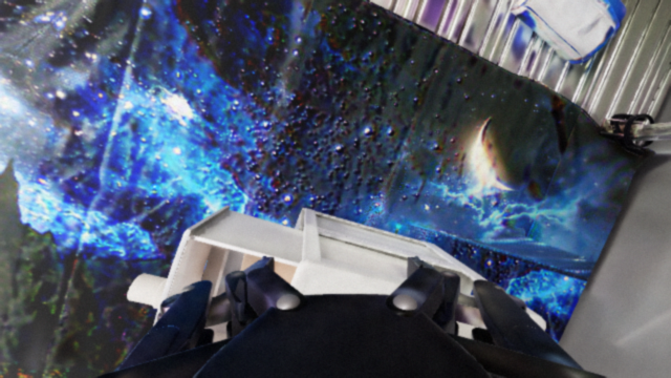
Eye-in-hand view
### What's the distance to point (488, 100) from the camera position (millimetres)?
385 mm

### How far back from the lens is point (142, 252) (millimetres)?
351 mm

### Camera distance of point (125, 169) (millimetres)?
333 mm

### Kindly provide the distance between point (14, 101) and point (298, 214). Report lengths in millimetres.
406 mm

### What's the depth of point (271, 195) in this frame (millimetres)?
363 mm

